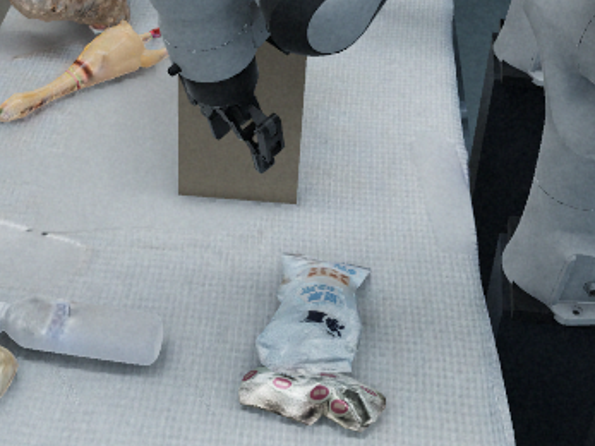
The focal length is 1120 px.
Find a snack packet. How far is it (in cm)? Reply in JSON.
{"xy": [333, 335], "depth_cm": 123.3}
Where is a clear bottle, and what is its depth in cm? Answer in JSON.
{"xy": [120, 333], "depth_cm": 120.0}
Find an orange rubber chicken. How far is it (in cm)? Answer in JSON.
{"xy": [95, 66], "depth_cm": 163.8}
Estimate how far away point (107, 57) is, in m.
1.64
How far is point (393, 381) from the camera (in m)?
1.23
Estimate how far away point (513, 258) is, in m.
1.34
